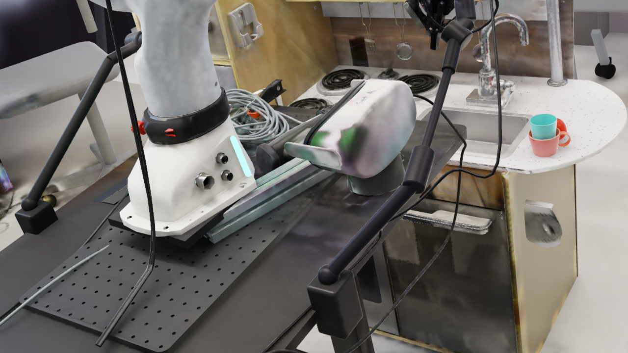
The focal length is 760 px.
Of the cup at pixel (546, 145) and the headset at pixel (349, 125), the one in front from the camera's view is the headset.
Measured from the camera, the coiled grey cable at pixel (263, 108) is one hundred forty-two centimetres away.
The depth of the faucet at pixel (502, 17) is one hundred fifty-six centimetres.
The distance between the lens and the hanging skimmer at pixel (402, 53) is one hundred eighty-two centimetres.
The headset at pixel (349, 125) and the hanging skimmer at pixel (402, 53) sit about eighty centimetres from each other.
Judging by eye, the spot at pixel (78, 54) is two hundred seventy-five centimetres from the camera.
Of the spot at pixel (524, 235) and the spot at pixel (47, 104), the more distant from the viewpoint is the spot at pixel (47, 104).
The z-distance from the camera to the spot at pixel (465, 209) is one hundred fifty-three centimetres.
